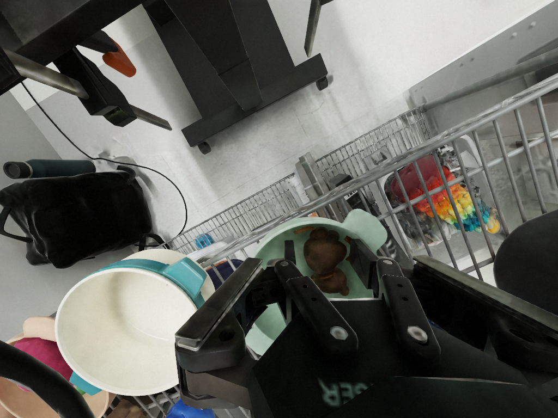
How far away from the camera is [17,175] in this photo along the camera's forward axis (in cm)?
67.3

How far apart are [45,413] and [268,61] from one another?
952 millimetres

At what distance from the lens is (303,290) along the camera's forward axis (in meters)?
0.088

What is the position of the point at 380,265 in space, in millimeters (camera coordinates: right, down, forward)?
(58, 32, 114)

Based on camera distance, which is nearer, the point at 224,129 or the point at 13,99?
the point at 224,129

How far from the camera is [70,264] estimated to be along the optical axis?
2.060ft

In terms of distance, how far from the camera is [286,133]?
88.0 cm

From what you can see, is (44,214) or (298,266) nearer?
(298,266)

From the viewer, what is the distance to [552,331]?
2.62 inches

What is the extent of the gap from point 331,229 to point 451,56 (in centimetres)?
108.1

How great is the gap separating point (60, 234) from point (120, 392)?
653 mm

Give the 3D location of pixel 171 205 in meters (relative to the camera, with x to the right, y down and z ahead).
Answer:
(-0.516, -0.017, 0.962)

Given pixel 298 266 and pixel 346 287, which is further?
pixel 298 266

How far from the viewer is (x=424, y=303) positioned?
0.363 ft

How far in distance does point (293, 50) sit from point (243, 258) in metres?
0.836

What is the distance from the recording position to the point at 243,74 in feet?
1.656

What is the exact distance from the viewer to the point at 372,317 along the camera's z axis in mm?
82

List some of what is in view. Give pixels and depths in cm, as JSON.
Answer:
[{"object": "white bowl", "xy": [109, 317], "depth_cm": 21.8}]
